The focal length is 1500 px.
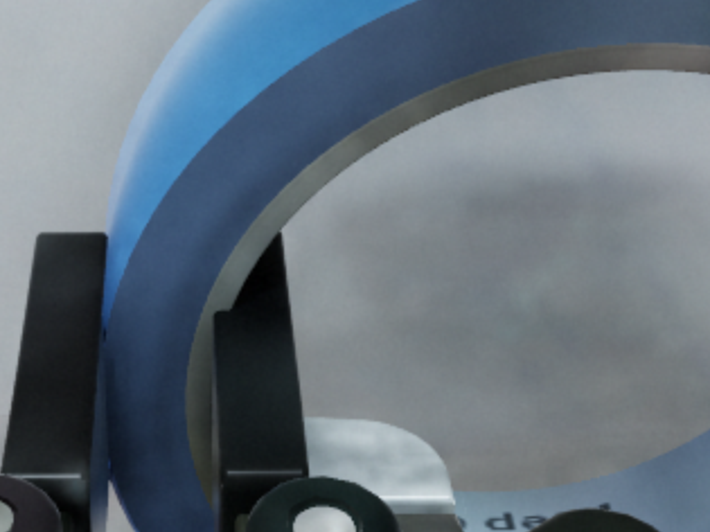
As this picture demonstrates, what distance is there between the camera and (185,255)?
0.436 feet

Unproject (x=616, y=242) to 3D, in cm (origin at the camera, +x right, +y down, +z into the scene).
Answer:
(3.4, -0.3, 20.1)

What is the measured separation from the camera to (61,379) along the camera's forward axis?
0.13m

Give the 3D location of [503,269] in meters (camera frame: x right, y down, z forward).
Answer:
(0.020, 0.000, 0.202)

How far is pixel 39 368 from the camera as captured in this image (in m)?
0.13

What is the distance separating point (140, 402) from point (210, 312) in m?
0.01

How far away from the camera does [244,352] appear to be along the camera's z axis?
132mm

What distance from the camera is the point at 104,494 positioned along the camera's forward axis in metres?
0.14

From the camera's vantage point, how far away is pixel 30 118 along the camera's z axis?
0.18m

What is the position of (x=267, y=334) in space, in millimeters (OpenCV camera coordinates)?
(-8, 6, 134)

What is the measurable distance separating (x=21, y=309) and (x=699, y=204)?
0.295ft

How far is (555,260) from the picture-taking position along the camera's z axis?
0.663 feet

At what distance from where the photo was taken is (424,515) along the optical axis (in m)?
0.12

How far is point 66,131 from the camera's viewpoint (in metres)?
0.18
